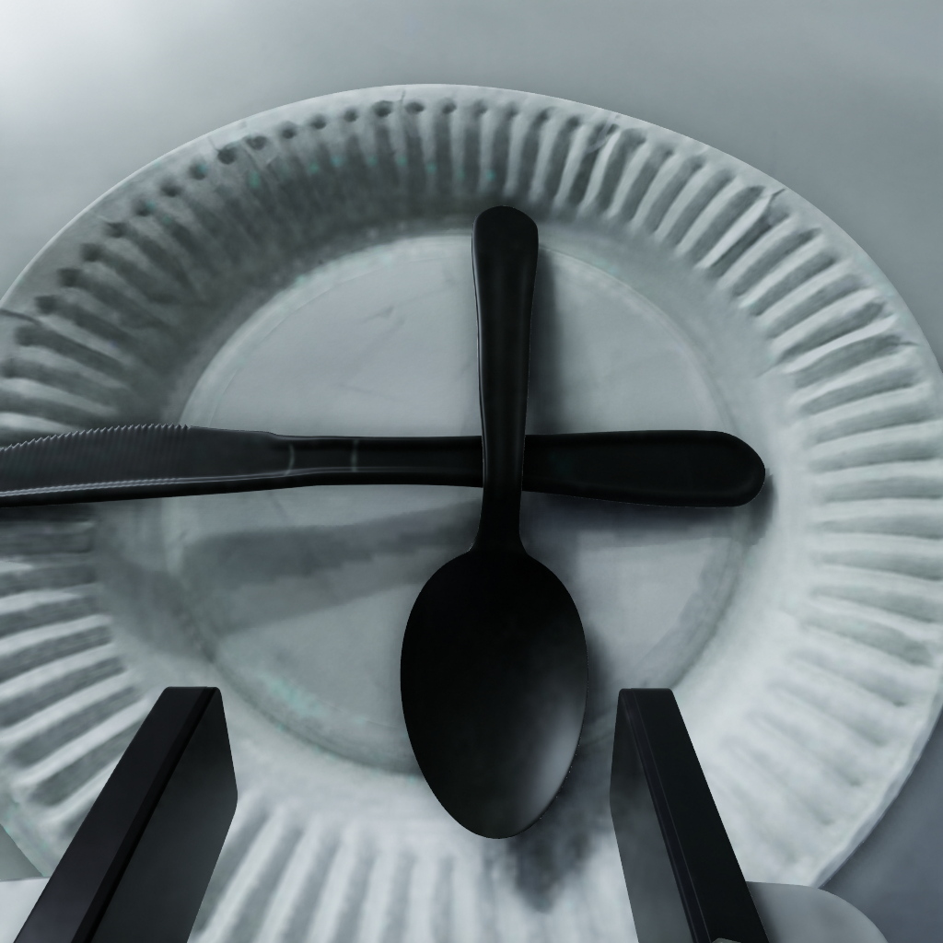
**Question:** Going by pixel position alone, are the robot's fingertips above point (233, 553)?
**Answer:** No

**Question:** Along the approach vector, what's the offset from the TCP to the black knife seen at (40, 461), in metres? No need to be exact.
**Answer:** 0.07

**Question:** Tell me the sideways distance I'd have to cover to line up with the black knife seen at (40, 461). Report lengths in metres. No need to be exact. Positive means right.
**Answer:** -0.09

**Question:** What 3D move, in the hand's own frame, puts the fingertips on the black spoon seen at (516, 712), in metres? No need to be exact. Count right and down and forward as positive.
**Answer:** [0.02, 0.03, 0.04]

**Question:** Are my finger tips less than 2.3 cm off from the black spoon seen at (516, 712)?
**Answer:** No

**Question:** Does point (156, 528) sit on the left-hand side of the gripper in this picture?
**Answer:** Yes

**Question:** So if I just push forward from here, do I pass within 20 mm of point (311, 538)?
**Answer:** No

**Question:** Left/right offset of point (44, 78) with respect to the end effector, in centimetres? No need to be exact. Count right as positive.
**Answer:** -13

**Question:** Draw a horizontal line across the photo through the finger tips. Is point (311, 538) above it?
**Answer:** Yes

